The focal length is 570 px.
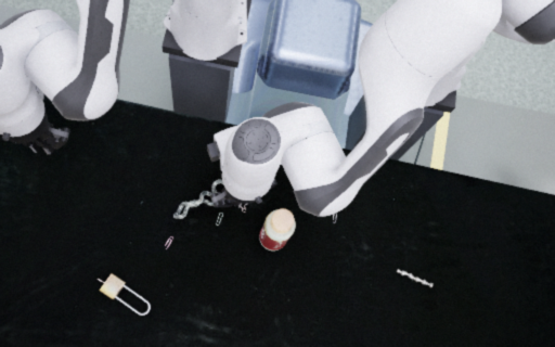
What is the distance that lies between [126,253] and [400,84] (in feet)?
2.211

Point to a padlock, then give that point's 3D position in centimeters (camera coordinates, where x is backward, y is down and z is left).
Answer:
[113, 282], at (-110.5, 20.9, 31.6)

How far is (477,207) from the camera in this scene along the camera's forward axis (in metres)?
1.265

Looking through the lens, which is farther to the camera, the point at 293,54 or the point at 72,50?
the point at 293,54

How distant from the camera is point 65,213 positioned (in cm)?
114.5

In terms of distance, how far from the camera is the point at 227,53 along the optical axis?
4.168 ft

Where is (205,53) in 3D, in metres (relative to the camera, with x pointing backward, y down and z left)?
(-1.247, -0.260, 0.156)

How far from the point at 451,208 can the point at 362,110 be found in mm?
419

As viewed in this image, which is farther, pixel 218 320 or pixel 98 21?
pixel 218 320

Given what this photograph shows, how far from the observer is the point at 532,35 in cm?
68.8

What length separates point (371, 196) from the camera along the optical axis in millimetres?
1240

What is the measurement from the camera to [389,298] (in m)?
1.178

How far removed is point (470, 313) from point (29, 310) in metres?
0.874

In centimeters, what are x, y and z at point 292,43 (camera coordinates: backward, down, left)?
(-131.7, -29.7, -3.4)

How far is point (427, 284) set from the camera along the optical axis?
1.191 meters

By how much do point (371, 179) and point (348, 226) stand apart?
11.9cm

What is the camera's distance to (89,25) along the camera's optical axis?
72.7cm
